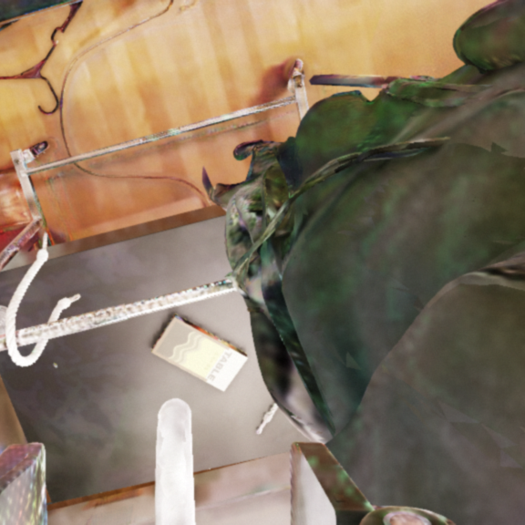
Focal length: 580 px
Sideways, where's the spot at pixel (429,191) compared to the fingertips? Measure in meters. 0.184 m to the right
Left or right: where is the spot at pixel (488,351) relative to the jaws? Right
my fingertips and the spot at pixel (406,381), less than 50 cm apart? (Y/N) Y
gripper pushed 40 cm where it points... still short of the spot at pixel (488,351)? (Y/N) N
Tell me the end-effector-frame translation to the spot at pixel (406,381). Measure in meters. 0.132 m to the right, 0.023 m down, 0.220 m forward
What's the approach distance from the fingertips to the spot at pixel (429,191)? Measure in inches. 12.3 in
